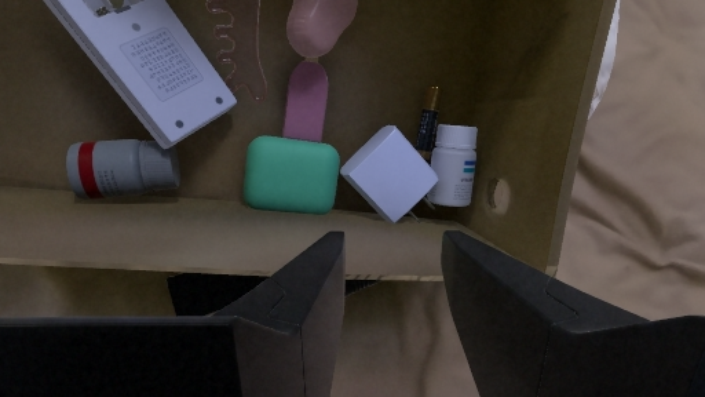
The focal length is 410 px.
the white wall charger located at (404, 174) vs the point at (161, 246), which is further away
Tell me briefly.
the white wall charger located at (404, 174)
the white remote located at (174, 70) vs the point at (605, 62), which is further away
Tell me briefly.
the point at (605, 62)
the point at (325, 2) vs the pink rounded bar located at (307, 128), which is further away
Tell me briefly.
the pink rounded bar located at (307, 128)
